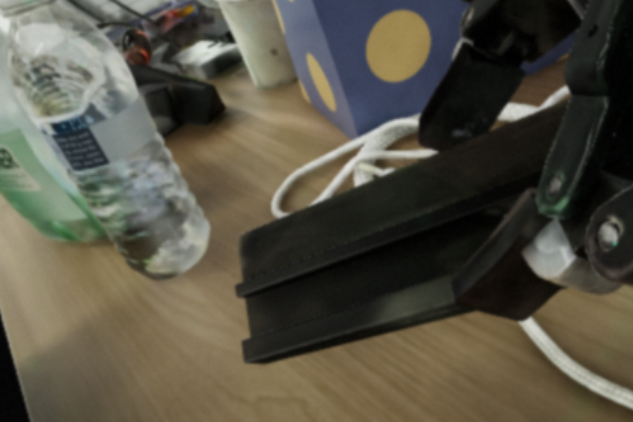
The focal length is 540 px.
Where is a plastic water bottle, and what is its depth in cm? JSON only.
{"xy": [56, 67], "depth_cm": 29.1}
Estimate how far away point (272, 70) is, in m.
0.601
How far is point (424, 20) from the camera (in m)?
0.394
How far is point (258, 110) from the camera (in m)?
0.578
